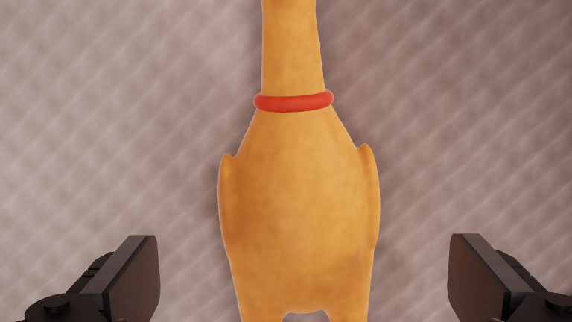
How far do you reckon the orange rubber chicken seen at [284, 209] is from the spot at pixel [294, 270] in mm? They're about 19 mm apart.
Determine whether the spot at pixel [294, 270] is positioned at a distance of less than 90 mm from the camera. no
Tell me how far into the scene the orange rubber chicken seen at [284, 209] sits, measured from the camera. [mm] 139 mm from the camera.
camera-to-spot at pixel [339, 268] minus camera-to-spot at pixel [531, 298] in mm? by 46 mm
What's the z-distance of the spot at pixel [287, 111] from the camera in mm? The spot at pixel [287, 111] sits about 139 mm away.
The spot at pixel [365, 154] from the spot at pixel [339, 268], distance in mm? roughly 35 mm
